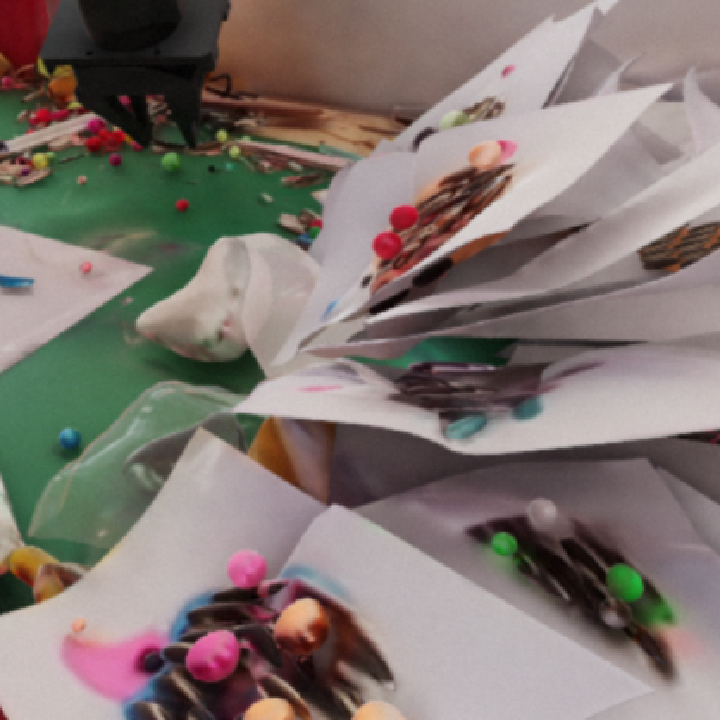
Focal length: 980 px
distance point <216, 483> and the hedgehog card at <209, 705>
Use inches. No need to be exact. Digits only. 3
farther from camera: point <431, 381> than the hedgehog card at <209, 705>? Yep.
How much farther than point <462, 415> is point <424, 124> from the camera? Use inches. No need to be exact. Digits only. 6
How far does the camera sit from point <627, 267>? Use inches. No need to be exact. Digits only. 18
